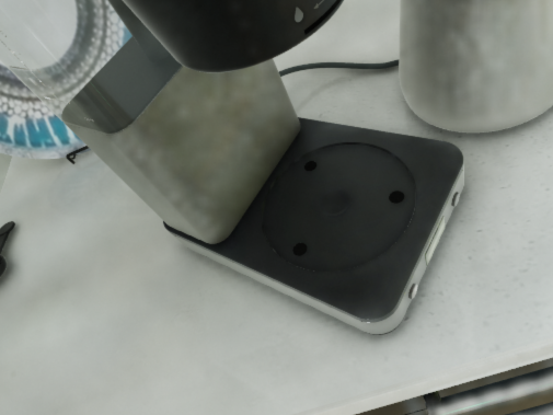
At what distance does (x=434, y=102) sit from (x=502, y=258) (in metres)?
0.154

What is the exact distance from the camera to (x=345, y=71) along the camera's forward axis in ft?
1.741

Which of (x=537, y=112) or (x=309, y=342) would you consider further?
(x=537, y=112)

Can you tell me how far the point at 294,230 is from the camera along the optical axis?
1.205 feet

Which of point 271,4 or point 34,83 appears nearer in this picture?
point 271,4

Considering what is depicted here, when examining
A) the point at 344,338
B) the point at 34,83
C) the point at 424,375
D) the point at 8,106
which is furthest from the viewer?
the point at 8,106

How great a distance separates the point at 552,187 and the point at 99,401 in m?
0.442

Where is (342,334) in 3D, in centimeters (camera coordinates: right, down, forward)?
(5.3, 10.4, 34.1)

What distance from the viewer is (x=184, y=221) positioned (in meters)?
0.367

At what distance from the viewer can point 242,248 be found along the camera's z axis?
0.373 meters

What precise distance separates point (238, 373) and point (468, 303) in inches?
7.62

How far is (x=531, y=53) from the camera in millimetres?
335

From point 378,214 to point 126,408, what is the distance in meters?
0.282

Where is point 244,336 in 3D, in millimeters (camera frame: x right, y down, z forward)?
(-29, 116, 370)

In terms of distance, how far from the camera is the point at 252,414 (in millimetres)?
329

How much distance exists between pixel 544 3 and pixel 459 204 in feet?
0.531

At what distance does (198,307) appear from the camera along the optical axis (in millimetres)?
405

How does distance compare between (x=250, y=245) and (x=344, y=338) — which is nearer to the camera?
(x=344, y=338)

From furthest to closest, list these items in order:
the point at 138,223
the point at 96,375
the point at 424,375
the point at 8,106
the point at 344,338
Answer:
1. the point at 8,106
2. the point at 138,223
3. the point at 96,375
4. the point at 344,338
5. the point at 424,375

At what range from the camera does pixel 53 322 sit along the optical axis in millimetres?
460

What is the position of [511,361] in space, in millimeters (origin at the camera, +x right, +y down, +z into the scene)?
(169, 111, 305)

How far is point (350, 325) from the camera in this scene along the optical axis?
1.126 ft

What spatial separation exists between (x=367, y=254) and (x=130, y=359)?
24.9 cm
